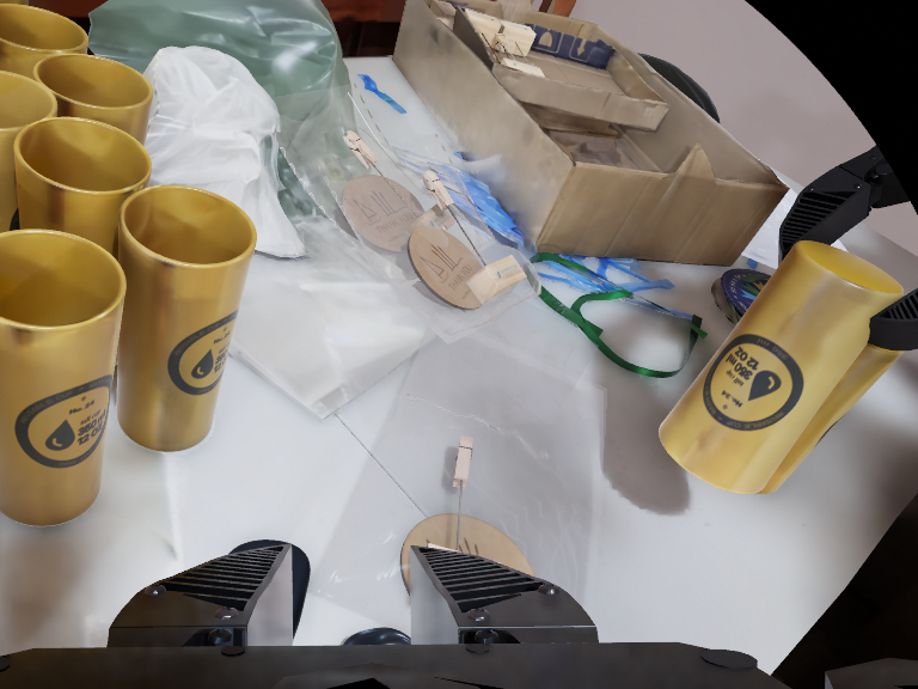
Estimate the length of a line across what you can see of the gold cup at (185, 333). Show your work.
True span ≈ 14.6 cm
Edges: (184, 449), (188, 185)
Span in pixels = √((188 − 184)² + (449 − 185)²) = 264 px
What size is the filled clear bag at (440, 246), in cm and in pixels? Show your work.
True span ≈ 17.0 cm
Edges: (371, 152), (494, 320)
Span in pixels = √((494 − 371)² + (320 − 152)²) = 208 px
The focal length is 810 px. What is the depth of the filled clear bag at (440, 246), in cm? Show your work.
Distance = focal length × true span / span in pixels = 810 × 17.0 / 208 = 66.2 cm
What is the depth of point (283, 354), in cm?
53.8
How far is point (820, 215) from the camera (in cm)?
43.9
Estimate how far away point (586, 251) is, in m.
0.76
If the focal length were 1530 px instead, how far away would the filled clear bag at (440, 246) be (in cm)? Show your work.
Distance = focal length × true span / span in pixels = 1530 × 17.0 / 208 = 125.0 cm
